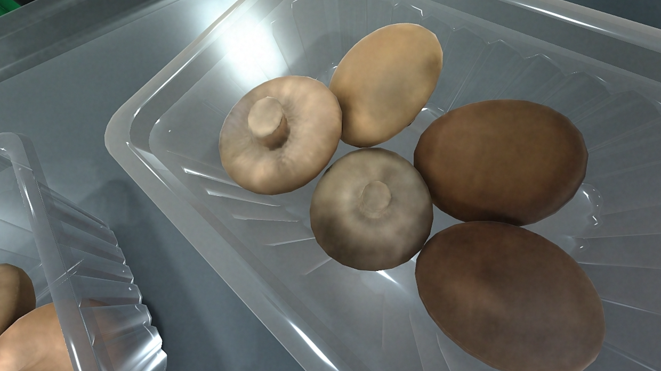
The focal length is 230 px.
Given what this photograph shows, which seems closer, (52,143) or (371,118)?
(371,118)

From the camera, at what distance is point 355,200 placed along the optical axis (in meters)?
0.080

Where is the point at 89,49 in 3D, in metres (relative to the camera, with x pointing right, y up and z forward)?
(-0.167, 0.095, 0.163)

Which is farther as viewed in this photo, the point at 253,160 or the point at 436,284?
the point at 253,160

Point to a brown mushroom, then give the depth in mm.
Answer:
(364,224), 78 mm

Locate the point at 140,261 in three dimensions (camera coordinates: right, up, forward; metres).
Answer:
(-0.086, -0.034, 0.106)

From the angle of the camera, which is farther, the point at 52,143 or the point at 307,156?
the point at 52,143

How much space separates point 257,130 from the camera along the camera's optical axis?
0.234ft

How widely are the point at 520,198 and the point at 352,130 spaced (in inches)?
2.18

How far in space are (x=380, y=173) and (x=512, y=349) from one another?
0.055 m

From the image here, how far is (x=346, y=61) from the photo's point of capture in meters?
0.086

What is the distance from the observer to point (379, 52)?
0.075 metres

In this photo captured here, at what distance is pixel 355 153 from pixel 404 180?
0.067 feet

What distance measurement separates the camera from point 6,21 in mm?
152

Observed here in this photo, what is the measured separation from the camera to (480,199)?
70 mm

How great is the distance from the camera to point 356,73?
0.079 m

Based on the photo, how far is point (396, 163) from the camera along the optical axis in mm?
81

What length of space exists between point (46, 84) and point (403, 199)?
0.789 ft
